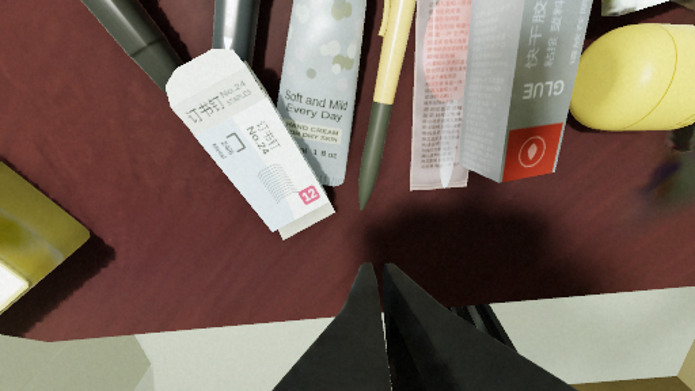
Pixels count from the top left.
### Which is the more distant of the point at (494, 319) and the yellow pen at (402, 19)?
the point at (494, 319)

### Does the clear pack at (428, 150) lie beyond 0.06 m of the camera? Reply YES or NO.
YES

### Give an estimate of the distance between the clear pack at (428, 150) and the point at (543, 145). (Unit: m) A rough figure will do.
~0.05 m

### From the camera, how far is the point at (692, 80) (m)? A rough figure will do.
~0.10 m

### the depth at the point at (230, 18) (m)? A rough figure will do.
~0.11 m

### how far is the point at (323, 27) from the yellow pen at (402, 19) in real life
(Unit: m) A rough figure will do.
~0.04 m

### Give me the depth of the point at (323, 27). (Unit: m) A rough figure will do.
~0.11 m

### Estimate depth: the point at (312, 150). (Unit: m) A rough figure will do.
~0.14 m

